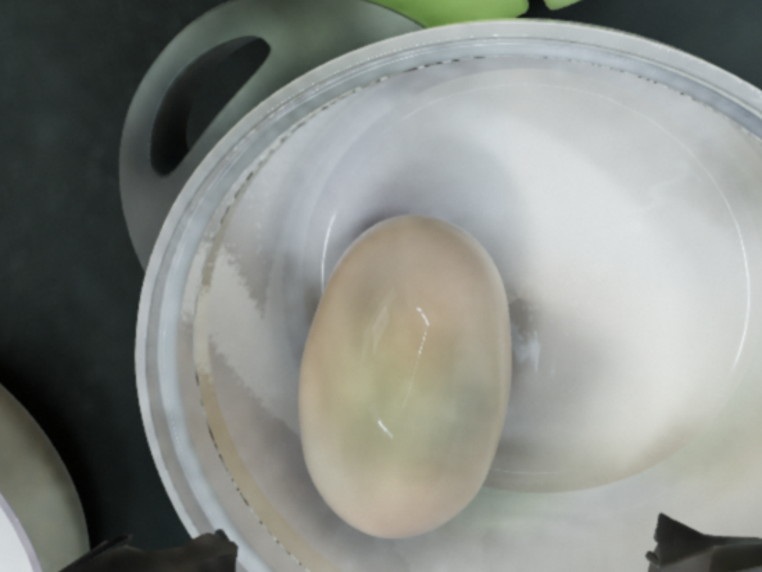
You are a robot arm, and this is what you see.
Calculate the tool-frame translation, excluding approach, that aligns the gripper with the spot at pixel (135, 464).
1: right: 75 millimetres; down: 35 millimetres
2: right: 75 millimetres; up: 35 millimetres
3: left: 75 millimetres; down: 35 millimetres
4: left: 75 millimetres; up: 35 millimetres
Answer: 3
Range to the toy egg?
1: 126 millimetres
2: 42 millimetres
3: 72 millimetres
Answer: 1
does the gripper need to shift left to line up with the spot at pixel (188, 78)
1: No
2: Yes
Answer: 2
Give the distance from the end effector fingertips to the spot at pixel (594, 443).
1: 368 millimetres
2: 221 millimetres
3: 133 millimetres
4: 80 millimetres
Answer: 4
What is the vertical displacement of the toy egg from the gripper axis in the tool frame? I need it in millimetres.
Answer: up: 12 millimetres
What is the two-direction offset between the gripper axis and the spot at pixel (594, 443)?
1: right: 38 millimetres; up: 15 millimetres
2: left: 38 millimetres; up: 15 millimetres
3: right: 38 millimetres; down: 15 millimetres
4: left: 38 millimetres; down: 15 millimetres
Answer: 3
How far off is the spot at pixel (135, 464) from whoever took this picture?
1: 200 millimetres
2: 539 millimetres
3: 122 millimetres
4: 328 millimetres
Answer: 1
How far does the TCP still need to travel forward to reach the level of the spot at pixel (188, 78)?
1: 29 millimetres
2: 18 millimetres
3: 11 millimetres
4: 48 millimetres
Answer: 1
